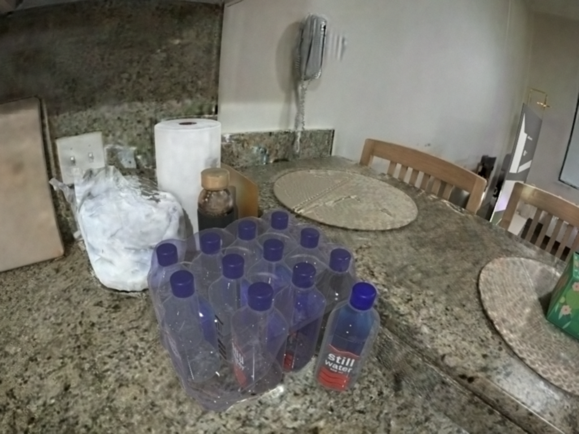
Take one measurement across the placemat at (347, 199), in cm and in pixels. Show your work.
Actual size ≈ 36.0 cm
Edges: (273, 185), (417, 214)
Apparent size = √((417 − 273)² + (214 − 185)²) = 147 px
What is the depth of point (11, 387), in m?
0.26
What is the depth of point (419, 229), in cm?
61.0
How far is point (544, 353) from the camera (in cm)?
27.8
